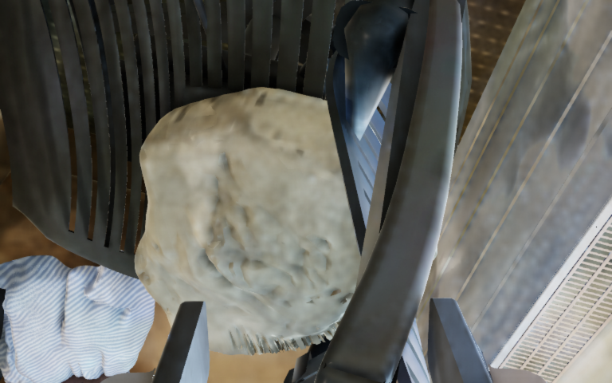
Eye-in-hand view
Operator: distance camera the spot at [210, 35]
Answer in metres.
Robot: 0.589 m.
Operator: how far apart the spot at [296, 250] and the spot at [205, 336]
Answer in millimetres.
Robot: 413 mm.
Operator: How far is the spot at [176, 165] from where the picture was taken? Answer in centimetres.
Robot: 57.5 cm.
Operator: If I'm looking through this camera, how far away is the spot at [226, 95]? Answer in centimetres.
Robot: 62.6 cm.
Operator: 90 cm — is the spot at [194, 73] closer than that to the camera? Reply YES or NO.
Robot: YES.
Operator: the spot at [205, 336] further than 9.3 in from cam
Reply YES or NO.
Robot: NO.
